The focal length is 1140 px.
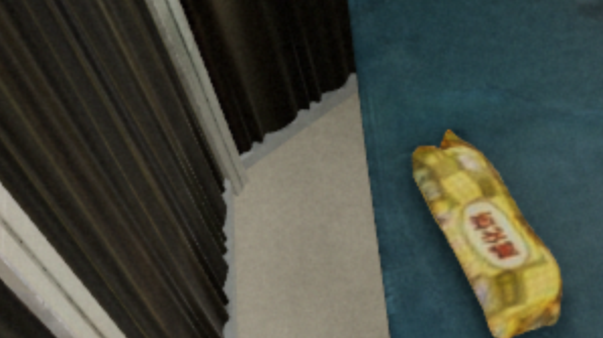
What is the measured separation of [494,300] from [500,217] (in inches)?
3.11

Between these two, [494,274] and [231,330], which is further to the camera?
[231,330]

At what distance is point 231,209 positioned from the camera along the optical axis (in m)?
1.895

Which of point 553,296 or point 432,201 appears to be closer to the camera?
point 553,296

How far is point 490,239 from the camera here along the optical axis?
3.278 ft

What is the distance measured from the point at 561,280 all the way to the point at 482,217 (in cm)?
8.9

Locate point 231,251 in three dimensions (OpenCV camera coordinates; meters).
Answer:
(-0.113, 0.135, 1.843)

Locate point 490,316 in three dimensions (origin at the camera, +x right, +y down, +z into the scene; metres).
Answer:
(0.162, 0.127, 0.976)

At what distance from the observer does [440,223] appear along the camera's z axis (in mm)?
1027

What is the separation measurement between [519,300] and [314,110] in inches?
40.16

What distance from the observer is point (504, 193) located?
1.025 metres

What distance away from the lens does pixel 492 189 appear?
40.45 inches

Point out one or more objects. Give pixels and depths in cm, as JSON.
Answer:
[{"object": "yellow biscuit pack", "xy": [462, 175], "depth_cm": 103.7}]

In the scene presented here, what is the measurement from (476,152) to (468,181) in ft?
0.108

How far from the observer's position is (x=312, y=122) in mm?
1978

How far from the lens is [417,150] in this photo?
1.075 m

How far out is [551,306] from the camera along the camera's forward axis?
975mm

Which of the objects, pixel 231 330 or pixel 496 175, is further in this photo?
pixel 231 330
